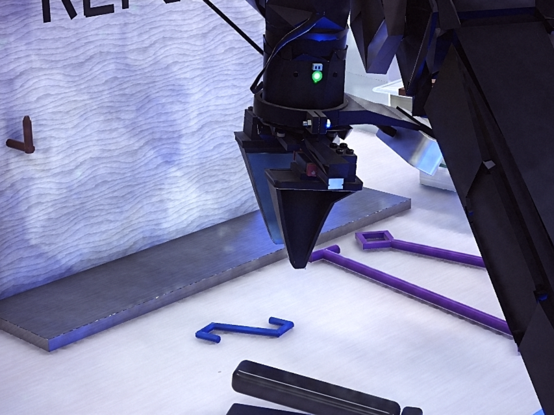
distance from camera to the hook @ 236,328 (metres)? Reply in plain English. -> The depth is 0.88 metres.
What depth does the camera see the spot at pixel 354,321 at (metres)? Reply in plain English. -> 0.90 metres from the camera.
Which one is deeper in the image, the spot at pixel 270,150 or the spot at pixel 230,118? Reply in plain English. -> Looks like the spot at pixel 230,118.
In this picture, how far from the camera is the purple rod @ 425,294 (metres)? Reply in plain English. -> It's 0.93 metres away.
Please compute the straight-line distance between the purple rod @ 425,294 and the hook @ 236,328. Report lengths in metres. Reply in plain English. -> Looks like 0.15 metres.
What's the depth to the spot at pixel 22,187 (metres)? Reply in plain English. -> It's about 0.91 metres away.
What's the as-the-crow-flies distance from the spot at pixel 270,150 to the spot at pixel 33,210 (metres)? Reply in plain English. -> I get 0.19 metres.
